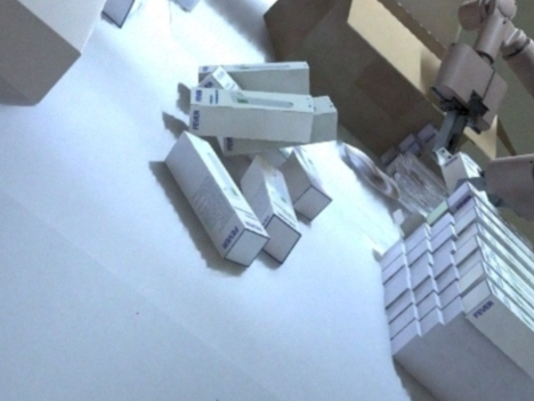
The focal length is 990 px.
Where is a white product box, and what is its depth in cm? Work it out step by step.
Position in the image: (453, 169)
Endpoints: (442, 173), (473, 163)
Span in the image = √((473 - 442)² + (173 - 163)²) = 33 px
Real span ≈ 5.6 cm
Distance from the camera = focal length × real span / span in the image = 990 × 5.6 / 33 = 168.0 cm
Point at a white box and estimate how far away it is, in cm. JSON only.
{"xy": [474, 201], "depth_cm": 144.7}
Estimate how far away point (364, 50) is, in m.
2.024
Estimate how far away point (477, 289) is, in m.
1.197
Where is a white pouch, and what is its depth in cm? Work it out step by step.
Position in the image: (357, 154)
Endpoints: (342, 144), (398, 198)
Span in the image = √((398 - 342)² + (198 - 144)²) = 78 px
Real span ≈ 14.8 cm
Distance from the camera = focal length × real span / span in the image = 990 × 14.8 / 78 = 187.8 cm
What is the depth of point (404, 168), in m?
1.940
